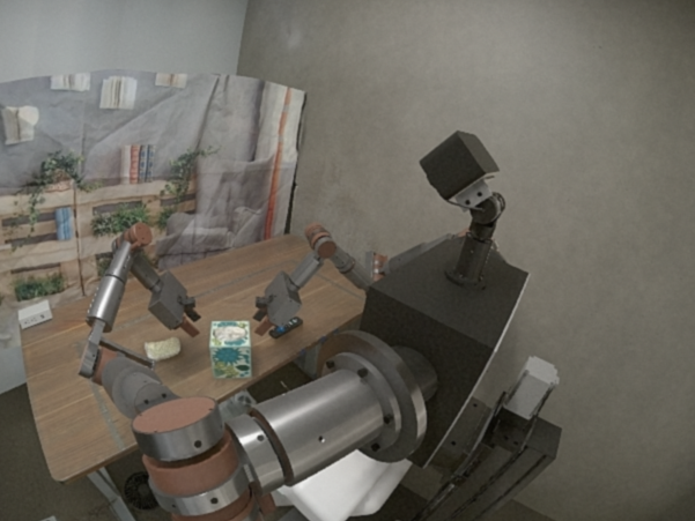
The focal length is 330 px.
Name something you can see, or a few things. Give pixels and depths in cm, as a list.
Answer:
- pale yellow sponge (170, 347): 89.4 cm
- floral tissue box (224, 359): 83.6 cm
- white box (30, 318): 78.6 cm

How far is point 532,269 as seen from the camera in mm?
1108

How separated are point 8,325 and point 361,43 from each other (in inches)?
75.46

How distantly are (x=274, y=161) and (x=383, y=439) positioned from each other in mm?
1481

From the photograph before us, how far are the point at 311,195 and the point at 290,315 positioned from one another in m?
1.040

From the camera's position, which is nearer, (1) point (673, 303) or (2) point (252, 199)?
(1) point (673, 303)

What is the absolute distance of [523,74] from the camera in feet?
3.074

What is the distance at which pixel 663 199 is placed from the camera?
28.78 inches

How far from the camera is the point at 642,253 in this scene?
0.819 m

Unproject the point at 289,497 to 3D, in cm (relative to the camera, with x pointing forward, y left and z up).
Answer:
(61.8, 13.2, -54.7)

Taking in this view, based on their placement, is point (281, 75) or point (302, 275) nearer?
point (302, 275)

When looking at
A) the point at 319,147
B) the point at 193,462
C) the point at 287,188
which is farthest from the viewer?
the point at 287,188

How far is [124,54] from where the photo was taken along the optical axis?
4.287 feet

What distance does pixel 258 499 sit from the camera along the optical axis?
265 mm

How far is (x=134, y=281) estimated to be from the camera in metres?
1.195

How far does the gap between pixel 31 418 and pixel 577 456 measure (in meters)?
2.916

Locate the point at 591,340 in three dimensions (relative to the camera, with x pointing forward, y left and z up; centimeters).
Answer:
(99.5, -93.0, -30.3)

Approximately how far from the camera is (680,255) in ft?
2.359
